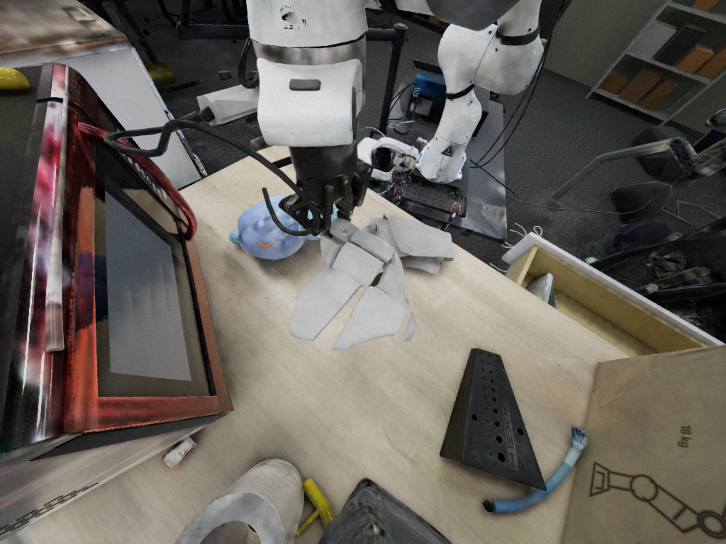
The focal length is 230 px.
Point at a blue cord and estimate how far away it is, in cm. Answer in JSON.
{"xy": [489, 506], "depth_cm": 34.5}
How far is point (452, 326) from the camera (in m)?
0.495
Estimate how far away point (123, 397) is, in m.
0.188
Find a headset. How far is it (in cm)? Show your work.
Location: (368, 151)
Endpoints: (388, 137), (388, 180)
Size in pixels = 180 − 137 = 43 px
True size ≈ 14.7 cm
Depth = focal length × true size ÷ size in pixels = 230 × 14.7 ÷ 43 = 78.6 cm
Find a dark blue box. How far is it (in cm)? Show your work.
Location: (432, 86)
Endpoints: (427, 94), (431, 63)
Size in pixels = √((431 − 427)² + (94 − 63)²) = 31 px
True size ≈ 13.3 cm
Depth = focal length × true size ÷ size in pixels = 230 × 13.3 ÷ 31 = 98.7 cm
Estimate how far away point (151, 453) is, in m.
0.306
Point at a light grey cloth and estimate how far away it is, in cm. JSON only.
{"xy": [371, 314], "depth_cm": 27.9}
